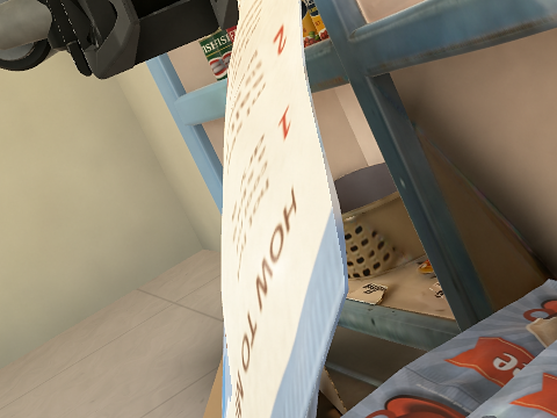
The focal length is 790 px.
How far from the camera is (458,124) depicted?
33.25 inches

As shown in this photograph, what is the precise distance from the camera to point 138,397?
65.18 inches

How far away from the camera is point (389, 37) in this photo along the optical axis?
73.1 centimetres

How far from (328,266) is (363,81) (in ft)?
2.466

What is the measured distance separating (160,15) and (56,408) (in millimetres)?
1599

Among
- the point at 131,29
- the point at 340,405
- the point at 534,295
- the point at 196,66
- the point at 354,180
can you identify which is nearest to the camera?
the point at 131,29

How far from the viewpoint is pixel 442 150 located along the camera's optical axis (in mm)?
836

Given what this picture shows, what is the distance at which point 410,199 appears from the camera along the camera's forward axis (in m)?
0.839

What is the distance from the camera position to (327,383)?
1.191m

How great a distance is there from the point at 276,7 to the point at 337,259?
0.055 m

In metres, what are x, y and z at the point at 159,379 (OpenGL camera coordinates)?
(-0.258, -0.369, -1.703)

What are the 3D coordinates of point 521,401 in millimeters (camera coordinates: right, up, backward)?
(107, -85, -351)

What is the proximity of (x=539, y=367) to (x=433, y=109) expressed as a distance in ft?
1.612

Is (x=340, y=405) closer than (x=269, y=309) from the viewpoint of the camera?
No

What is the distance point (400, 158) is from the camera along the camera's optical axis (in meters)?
0.817

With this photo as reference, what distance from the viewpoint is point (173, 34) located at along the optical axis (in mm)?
408

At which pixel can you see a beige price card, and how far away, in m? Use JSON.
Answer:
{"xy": [370, 294], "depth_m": 1.136}

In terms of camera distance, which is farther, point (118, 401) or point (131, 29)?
point (118, 401)

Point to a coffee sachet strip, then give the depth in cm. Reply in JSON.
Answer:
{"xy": [261, 309], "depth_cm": 8.4}
